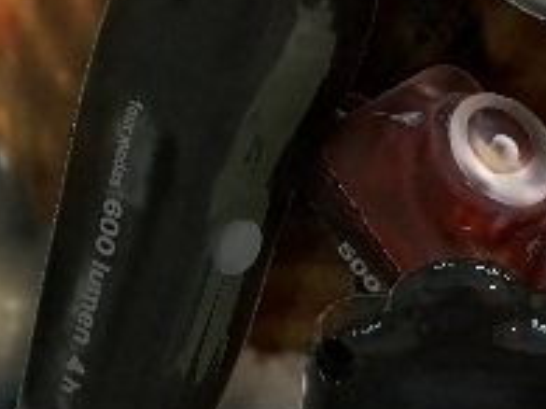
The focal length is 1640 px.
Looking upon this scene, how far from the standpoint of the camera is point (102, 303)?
254 mm

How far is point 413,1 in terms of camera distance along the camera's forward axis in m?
0.270

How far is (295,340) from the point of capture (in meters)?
0.283

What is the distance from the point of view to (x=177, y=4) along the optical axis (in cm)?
24.0

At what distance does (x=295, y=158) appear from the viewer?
9.89 inches

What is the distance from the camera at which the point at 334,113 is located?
0.252m
